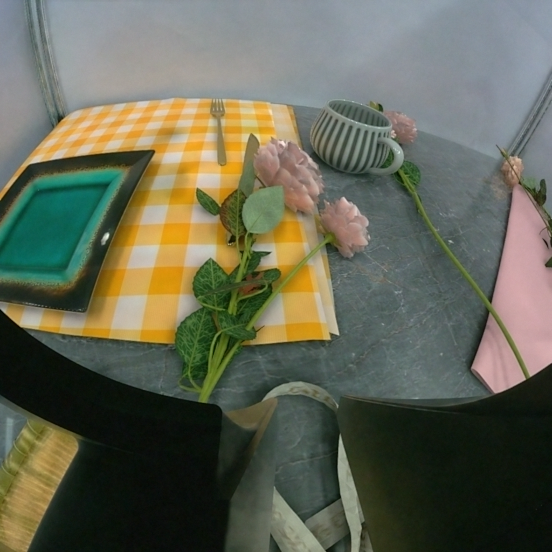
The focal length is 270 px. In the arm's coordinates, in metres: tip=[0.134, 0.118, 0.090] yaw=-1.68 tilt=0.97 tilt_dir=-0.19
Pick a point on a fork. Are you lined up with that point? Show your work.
Fork: pixel (220, 156)
Where the gripper would land, going straight down: (278, 421)
Offset right in the picture ~ -0.071 m
Offset up in the picture ~ 0.279 m
Picture right, in the arm's axes = (cos(yaw), sin(yaw)) = (cos(-1.68), sin(-1.68)) = (-0.109, -0.994)
Picture up, in the arm's axes = (-sin(yaw), cos(yaw)) = (0.994, -0.109)
Move = offset right * picture right + offset up * picture up = -0.071 * (-0.109, -0.994) + 0.279 * (0.994, -0.109) = (0.285, 0.040) m
New position = tip + move = (0.134, 0.118) + (0.285, 0.040) = (0.419, 0.158) m
Distance to move = sqrt(0.285**2 + 0.040**2) = 0.288 m
Lined up (within 0.02 m)? 0.288 >= 0.02, so no
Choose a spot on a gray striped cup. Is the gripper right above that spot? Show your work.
Gray striped cup: pixel (339, 139)
Where the gripper would land, going straight down: (278, 421)
Offset right in the picture ~ 0.066 m
Offset up in the picture ~ 0.280 m
Picture right, in the arm's axes = (cos(yaw), sin(yaw)) = (cos(-1.68), sin(-1.68)) = (-0.109, -0.994)
Picture up, in the arm's axes = (-sin(yaw), cos(yaw)) = (0.994, -0.109)
Move = offset right * picture right + offset up * picture up = 0.066 * (-0.109, -0.994) + 0.280 * (0.994, -0.109) = (0.271, -0.096) m
New position = tip + move = (0.134, 0.118) + (0.271, -0.096) = (0.405, 0.022) m
Distance to move = sqrt(0.271**2 + (-0.096)**2) = 0.288 m
Lined up (within 0.02 m)? 0.288 >= 0.02, so no
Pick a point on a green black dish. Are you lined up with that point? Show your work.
Green black dish: pixel (36, 248)
Where the gripper would land, going straight down: (278, 421)
Offset right in the picture ~ -0.242 m
Offset up in the picture ~ 0.120 m
Picture right, in the arm's axes = (cos(yaw), sin(yaw)) = (cos(-1.68), sin(-1.68)) = (-0.109, -0.994)
Picture up, in the arm's axes = (-sin(yaw), cos(yaw)) = (0.994, -0.109)
Move = offset right * picture right + offset up * picture up = -0.242 * (-0.109, -0.994) + 0.120 * (0.994, -0.109) = (0.146, 0.227) m
New position = tip + move = (0.134, 0.118) + (0.146, 0.227) = (0.280, 0.345) m
Distance to move = sqrt(0.146**2 + 0.227**2) = 0.270 m
Lined up (within 0.02 m)? 0.270 >= 0.02, so no
